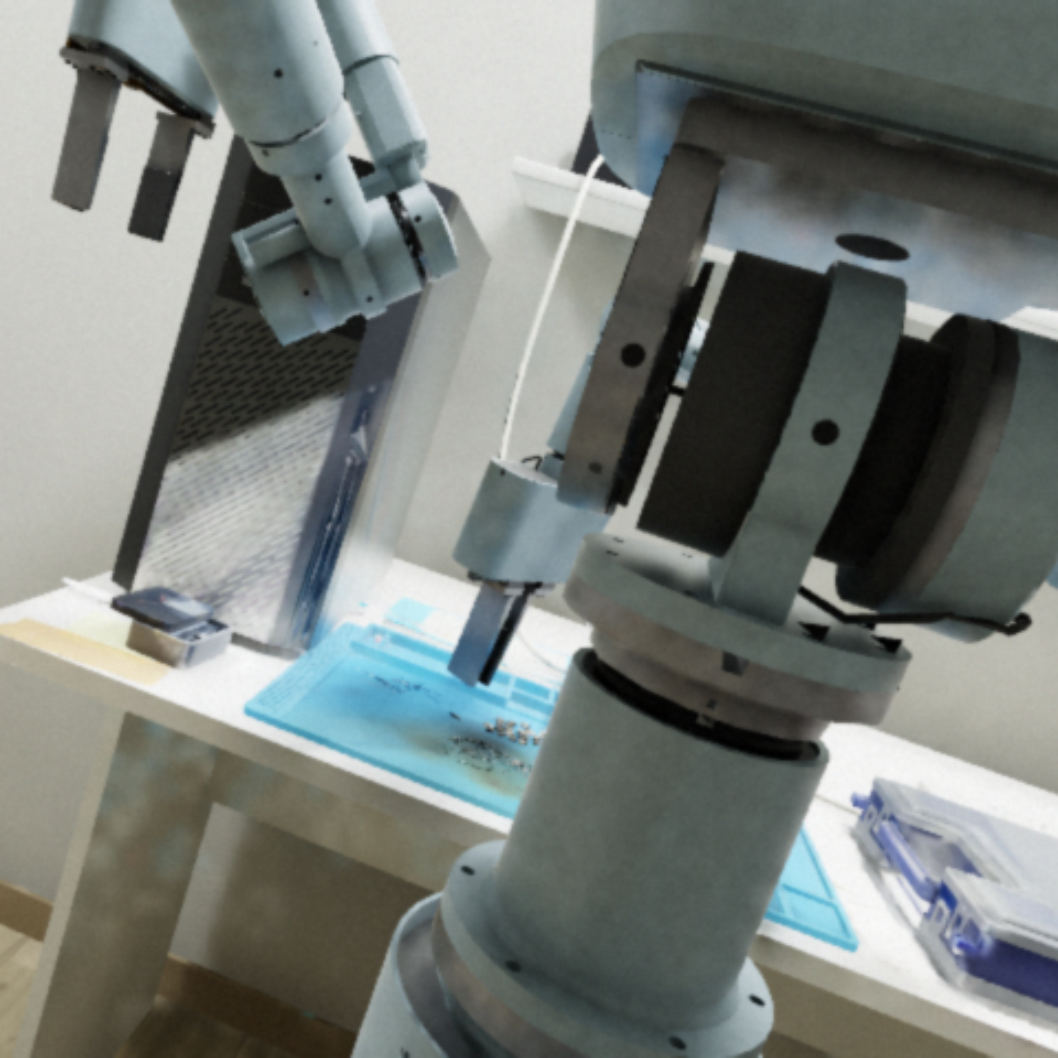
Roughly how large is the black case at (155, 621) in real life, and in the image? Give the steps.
Real size ≈ 10.4 cm
Edge pixels: (110, 603), (226, 651)
Size in the image = √((226 − 110)² + (651 − 603)²) = 126 px
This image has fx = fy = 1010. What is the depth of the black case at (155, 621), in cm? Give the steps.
Depth = focal length × real size / size in the image = 1010 × 10.4 / 126 = 83.4 cm
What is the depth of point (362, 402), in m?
0.840
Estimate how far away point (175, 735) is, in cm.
119.8
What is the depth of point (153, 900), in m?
1.350
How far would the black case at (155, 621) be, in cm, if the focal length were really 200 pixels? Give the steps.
Depth = focal length × real size / size in the image = 200 × 10.4 / 126 = 16.5 cm
